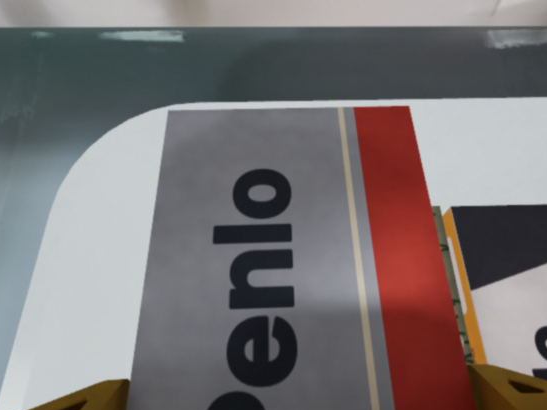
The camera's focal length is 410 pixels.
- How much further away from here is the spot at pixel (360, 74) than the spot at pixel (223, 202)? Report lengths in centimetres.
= 12.3
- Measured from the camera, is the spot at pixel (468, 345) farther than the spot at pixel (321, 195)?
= yes
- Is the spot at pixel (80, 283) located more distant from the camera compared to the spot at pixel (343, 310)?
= yes
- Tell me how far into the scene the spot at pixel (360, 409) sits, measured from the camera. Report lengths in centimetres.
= 8.2
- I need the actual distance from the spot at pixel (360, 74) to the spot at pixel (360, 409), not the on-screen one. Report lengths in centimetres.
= 18.5
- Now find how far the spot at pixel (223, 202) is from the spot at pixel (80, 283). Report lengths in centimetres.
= 5.6
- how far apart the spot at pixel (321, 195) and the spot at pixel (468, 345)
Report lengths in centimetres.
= 8.9
